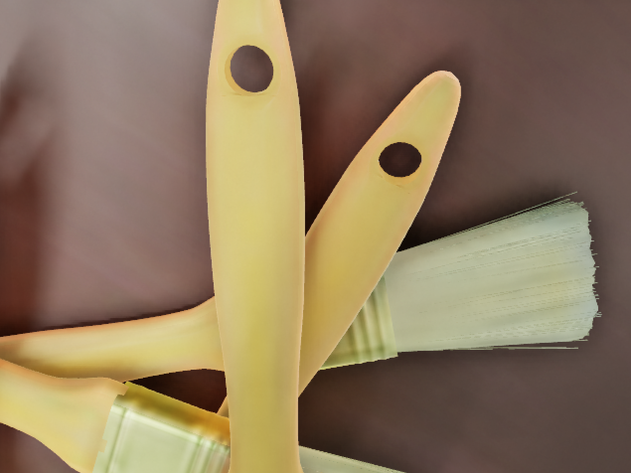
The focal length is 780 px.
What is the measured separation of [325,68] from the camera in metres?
0.150

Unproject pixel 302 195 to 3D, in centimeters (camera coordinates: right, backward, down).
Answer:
(-0.2, -12.7, -0.7)

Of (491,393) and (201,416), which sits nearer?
(201,416)

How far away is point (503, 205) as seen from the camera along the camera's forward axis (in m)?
0.161

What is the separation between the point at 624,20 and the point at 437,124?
0.047 metres

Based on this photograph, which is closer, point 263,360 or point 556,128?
point 263,360

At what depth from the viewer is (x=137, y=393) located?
15.4 centimetres

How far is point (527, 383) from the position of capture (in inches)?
6.94

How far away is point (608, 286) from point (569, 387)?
25mm

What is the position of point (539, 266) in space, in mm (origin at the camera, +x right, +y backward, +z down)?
(44, -154, 6)

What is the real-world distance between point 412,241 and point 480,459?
5.7cm

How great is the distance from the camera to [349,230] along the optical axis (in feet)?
0.463

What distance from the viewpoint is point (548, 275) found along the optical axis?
0.155 m

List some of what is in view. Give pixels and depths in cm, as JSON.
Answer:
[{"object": "yellow paintbrush", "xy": [269, 239], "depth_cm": 12.8}]

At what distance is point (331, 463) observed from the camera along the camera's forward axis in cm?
15.2

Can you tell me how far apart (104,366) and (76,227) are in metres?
0.029

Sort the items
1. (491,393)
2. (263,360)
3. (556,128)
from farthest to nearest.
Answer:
1. (491,393)
2. (556,128)
3. (263,360)

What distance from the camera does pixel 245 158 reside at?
0.407ft
